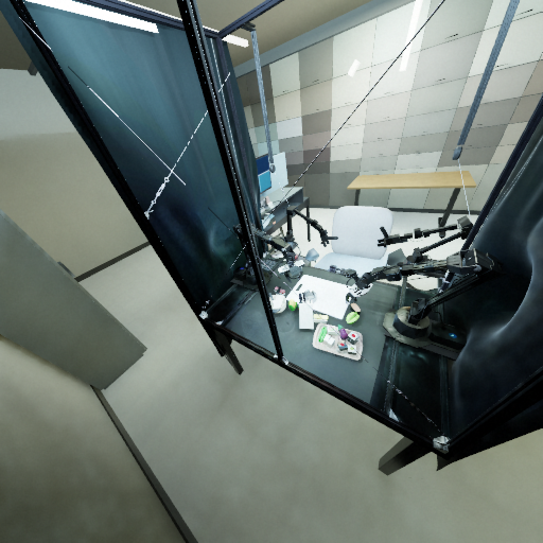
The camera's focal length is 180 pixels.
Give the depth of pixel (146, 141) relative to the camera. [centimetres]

roughly 76.0 cm

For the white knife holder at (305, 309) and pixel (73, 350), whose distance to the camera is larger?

pixel (73, 350)

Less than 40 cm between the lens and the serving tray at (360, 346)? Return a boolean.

false

